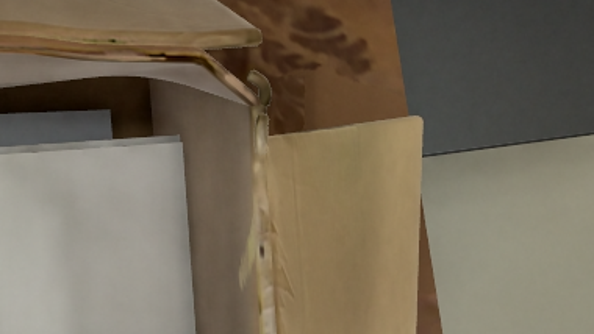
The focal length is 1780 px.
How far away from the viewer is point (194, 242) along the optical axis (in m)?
0.721

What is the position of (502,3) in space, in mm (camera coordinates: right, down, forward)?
(162, -128, 1390)

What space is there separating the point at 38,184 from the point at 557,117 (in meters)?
0.754

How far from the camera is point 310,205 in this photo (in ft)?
2.113

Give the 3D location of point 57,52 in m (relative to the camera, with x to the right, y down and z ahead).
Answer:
(-0.080, -0.038, 0.593)

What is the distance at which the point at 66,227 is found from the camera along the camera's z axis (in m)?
0.716

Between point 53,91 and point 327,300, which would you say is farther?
point 53,91

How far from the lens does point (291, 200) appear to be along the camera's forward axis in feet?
2.065

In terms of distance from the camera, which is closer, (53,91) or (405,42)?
(53,91)

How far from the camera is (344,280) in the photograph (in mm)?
672

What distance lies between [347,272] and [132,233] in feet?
0.325

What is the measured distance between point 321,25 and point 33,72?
7.45 inches

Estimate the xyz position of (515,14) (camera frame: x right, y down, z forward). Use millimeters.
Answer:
(172, -120, 1392)

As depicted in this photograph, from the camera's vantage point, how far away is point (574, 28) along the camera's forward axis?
140.4cm

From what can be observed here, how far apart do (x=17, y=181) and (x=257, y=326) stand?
0.143 meters

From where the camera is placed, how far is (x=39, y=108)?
78.2 centimetres

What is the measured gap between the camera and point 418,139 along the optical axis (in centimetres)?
74.6

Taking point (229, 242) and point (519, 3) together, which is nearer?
point (229, 242)

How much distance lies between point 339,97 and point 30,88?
14.1 cm

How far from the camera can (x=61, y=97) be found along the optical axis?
784 millimetres

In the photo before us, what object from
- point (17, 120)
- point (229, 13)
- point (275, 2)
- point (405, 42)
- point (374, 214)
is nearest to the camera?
point (229, 13)

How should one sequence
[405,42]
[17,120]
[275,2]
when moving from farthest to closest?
[405,42], [275,2], [17,120]

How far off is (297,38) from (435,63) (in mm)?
573
